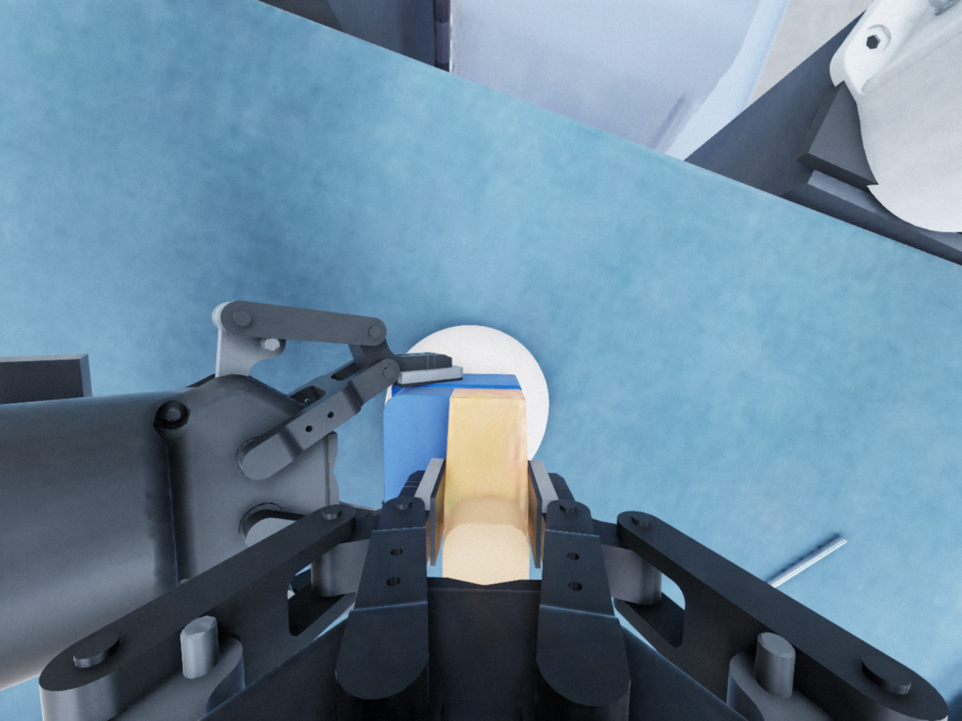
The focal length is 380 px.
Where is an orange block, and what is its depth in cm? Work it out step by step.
Pixel: (496, 459)
Endpoints: (444, 486), (528, 486)
Apparent size = 528 − 444 = 84 px
True size ≈ 3.0 cm
Distance = focal length × true size / apparent size = 380 × 3.0 / 84 = 13.6 cm
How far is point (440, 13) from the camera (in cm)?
32.1
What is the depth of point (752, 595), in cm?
7.3
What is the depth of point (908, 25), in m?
0.23
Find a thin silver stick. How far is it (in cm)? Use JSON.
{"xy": [801, 563], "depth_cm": 27.7}
